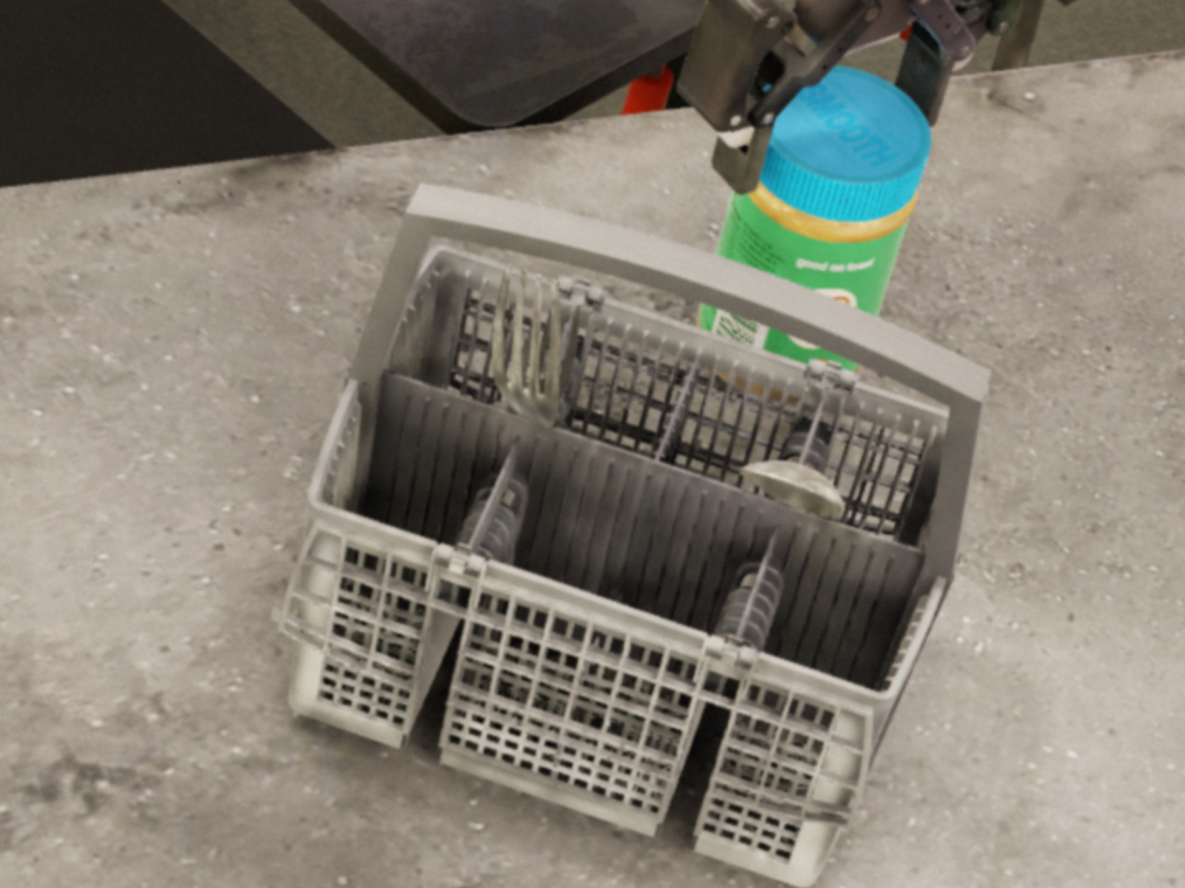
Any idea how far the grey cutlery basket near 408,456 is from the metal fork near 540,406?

0.08 m

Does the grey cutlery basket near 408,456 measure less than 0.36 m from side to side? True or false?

true

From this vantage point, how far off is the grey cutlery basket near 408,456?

1.31 m

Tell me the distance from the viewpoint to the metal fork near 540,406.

1.24 m

